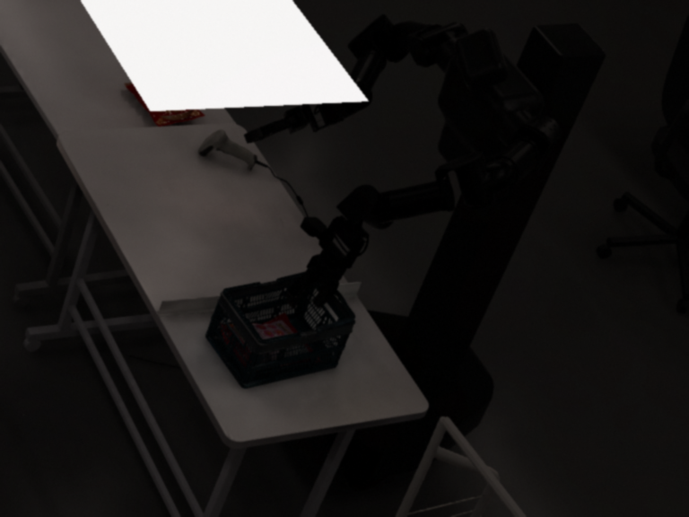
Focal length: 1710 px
Relative to the camera, the white wire rack located at (x=437, y=451) sits at a depth of 3.6 meters.
The white divider strip located at (x=179, y=304) lies at a distance from the dark teal crate located at (x=346, y=317) of about 0.4 meters.
Seen from the camera, the grey scanner located at (x=224, y=146) lies at a depth of 4.9 meters.
The range from the camera to the white divider strip located at (x=179, y=304) is 4.4 meters.
The depth of the dark teal crate located at (x=346, y=317) is 4.4 meters.
The photo places pixel (x=175, y=464) at a depth of 4.6 meters.
Of pixel (x=104, y=189) and pixel (x=649, y=418), the camera is farther from pixel (x=649, y=418).
